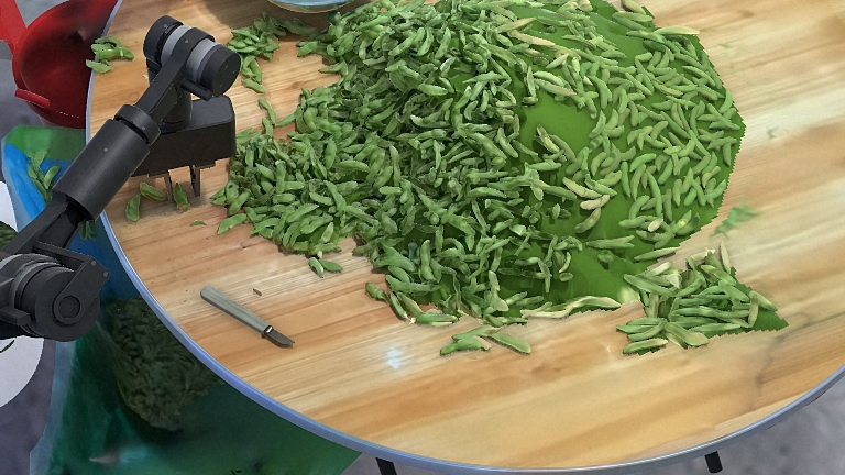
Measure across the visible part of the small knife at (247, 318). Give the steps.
Actual size ≈ 13.5 cm
Edge pixels: (202, 289), (289, 345)
Size in pixels = √((289 - 202)² + (345 - 289)²) = 103 px
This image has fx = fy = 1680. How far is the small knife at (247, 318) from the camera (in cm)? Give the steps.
Depth = focal length · actual size / size in pixels = 1680 · 13.5 / 103 = 220.2 cm
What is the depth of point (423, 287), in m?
2.085
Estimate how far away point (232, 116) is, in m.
2.067
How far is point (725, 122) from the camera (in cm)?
229.0
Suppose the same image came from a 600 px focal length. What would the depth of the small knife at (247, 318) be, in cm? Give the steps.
Depth = focal length · actual size / size in pixels = 600 · 13.5 / 103 = 78.6 cm
